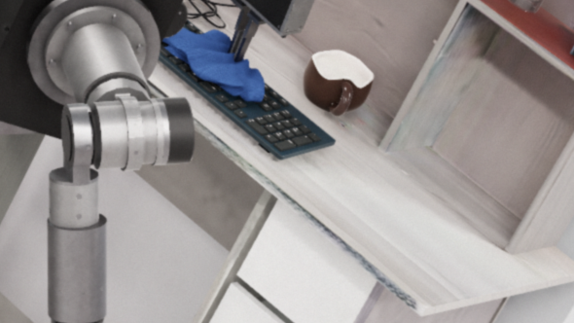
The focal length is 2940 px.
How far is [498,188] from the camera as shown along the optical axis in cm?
441.9

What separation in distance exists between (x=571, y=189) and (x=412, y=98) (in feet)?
0.883

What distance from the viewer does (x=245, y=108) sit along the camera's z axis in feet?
13.815

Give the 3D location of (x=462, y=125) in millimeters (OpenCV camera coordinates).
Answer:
(266, -55, 4448)

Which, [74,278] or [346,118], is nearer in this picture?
[74,278]

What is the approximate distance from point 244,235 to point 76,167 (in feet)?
3.176

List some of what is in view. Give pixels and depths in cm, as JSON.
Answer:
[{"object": "blue cloth", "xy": [208, 65], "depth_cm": 422.3}, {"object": "dark brown mug", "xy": [322, 80], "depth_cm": 436.6}, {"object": "black keyboard", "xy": [287, 134], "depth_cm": 418.6}]

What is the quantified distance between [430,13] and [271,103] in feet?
1.153

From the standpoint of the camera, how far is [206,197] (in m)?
4.639

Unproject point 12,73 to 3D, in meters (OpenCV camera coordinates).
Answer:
(-0.321, -0.103, 3.429)

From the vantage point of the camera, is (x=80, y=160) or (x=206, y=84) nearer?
(x=80, y=160)

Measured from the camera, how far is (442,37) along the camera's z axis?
4.287 metres

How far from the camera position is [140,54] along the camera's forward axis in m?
3.404

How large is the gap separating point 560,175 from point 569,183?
49 millimetres

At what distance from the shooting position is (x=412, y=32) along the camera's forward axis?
4.481 meters

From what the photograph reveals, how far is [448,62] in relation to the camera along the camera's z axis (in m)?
4.335

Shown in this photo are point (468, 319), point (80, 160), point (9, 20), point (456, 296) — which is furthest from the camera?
point (468, 319)

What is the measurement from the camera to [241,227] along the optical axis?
4.607 metres
